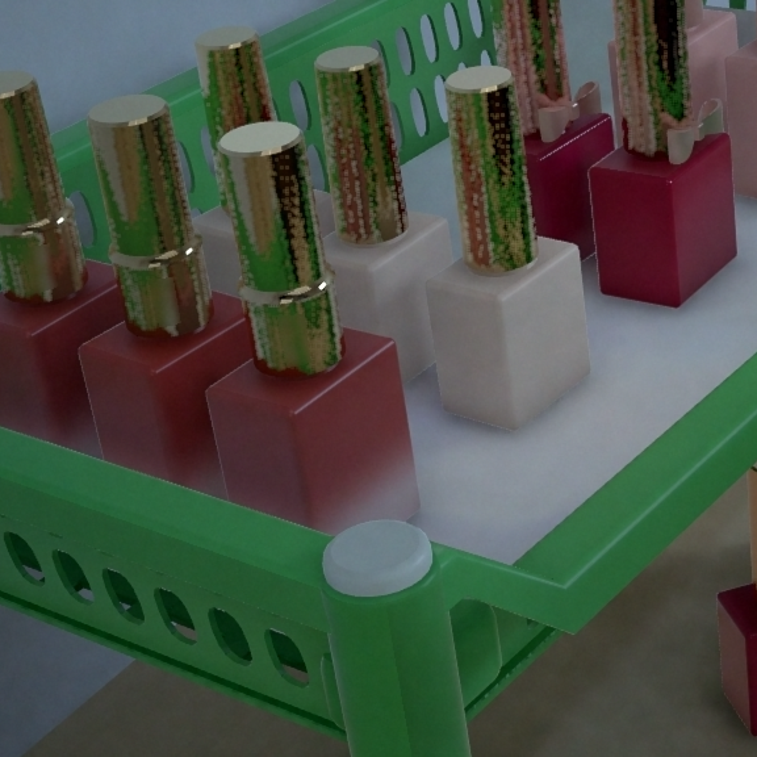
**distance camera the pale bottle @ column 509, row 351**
40.6 cm

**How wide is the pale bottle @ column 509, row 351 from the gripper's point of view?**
3.4 cm

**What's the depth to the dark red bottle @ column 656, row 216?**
44.8 cm

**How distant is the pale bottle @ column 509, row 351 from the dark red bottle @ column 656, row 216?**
6.1 cm

